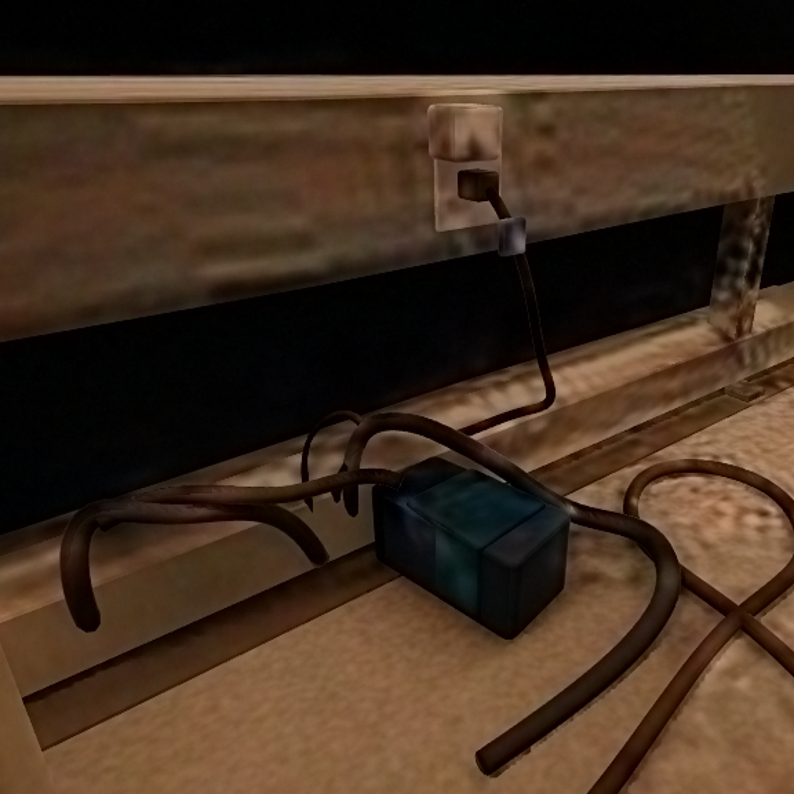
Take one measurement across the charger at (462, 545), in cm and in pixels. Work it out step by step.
Physical size ≈ 10.4 cm
Edge pixels: (432, 594), (503, 482)
Size in pixels = √((503 − 432)² + (594 − 482)²) = 133 px
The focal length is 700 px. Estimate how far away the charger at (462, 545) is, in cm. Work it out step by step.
Distance = focal length × physical size ÷ size in pixels = 700 × 10.4 ÷ 133 = 54.7 cm
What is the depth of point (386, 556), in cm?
58.2
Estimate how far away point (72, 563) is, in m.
0.43
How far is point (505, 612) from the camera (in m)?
0.50
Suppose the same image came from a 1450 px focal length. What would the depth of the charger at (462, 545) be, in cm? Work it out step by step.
Distance = focal length × physical size ÷ size in pixels = 1450 × 10.4 ÷ 133 = 113.4 cm
